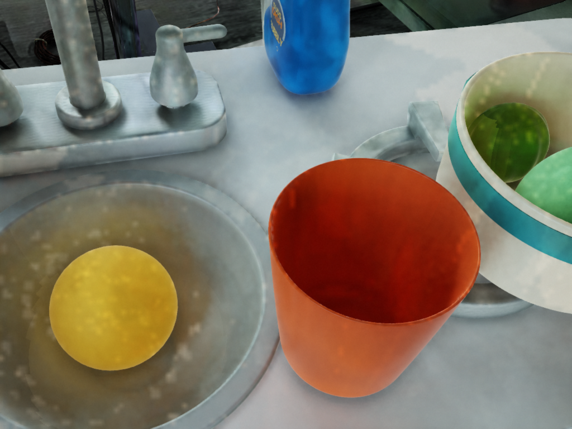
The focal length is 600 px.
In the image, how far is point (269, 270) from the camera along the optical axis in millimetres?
305

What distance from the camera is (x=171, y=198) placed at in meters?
0.343

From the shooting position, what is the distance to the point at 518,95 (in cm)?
31.5

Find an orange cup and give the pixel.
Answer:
(363,260)

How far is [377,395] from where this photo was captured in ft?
0.880

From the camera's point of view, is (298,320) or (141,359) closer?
(298,320)

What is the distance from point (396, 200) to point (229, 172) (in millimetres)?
126

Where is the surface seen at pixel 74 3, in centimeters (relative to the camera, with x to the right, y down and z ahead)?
(-10.4, -10.4, 29.6)

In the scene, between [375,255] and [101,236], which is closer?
[375,255]

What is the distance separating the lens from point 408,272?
0.889 feet

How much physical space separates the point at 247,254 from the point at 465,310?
11.5 cm

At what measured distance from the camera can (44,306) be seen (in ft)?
1.101

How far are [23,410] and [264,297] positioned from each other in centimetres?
12.6

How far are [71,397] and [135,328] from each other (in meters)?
0.058

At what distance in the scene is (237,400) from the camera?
260 mm

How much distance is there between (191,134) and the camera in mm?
350

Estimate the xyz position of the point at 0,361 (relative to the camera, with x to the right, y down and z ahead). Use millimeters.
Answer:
(-143, 73, 300)

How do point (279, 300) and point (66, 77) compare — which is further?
point (66, 77)

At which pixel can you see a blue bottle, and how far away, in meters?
[320,35], 0.361 meters
